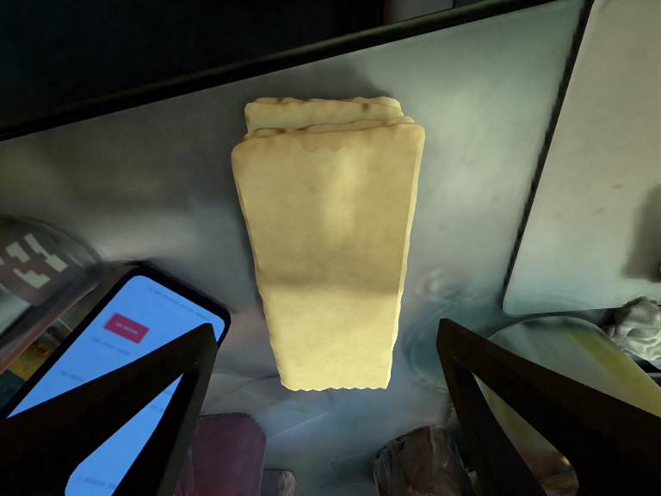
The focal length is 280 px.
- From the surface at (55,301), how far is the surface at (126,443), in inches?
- approximately 4 inches
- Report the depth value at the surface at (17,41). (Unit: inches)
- approximately 32 inches
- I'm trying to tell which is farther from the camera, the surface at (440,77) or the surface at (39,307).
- the surface at (39,307)
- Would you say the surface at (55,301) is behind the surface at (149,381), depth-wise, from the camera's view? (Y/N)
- Y
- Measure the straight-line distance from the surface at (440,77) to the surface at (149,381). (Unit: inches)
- approximately 6 inches
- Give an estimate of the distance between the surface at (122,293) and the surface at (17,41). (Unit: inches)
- approximately 46 inches
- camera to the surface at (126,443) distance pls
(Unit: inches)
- approximately 6 inches
